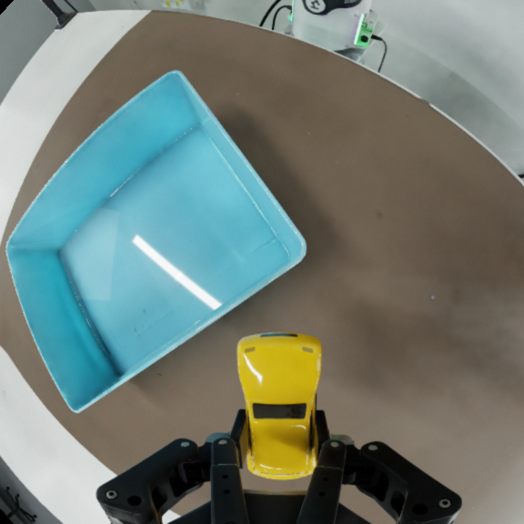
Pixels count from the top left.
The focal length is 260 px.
Prompt: To point the jaws dead-on at the light blue box at pixel (x=198, y=226), how much should they move horizontally and vertically in the tool frame? Use a full sentence.
Response: Before approaching the light blue box at pixel (x=198, y=226), the arm must first move 10.3 centimetres to the left and 15.1 centimetres up.

Prompt: Looking down the gripper's axis, how far ahead of the tips is the light blue box at pixel (x=198, y=226)? Use a full sentence.
Response: Measured along the approach axis, the fingertips are short of the light blue box at pixel (x=198, y=226) by 14.0 centimetres.

